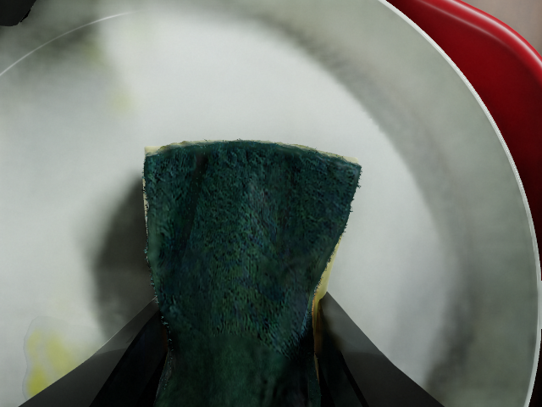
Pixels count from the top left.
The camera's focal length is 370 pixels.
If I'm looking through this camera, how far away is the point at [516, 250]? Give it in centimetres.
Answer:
9.9 cm
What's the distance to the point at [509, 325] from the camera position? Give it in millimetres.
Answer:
100 mm
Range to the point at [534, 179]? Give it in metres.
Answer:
0.119 m
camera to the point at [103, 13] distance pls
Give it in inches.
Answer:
4.3 in
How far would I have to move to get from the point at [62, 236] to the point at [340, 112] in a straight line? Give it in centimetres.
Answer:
9.2 cm
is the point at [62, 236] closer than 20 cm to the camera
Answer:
yep
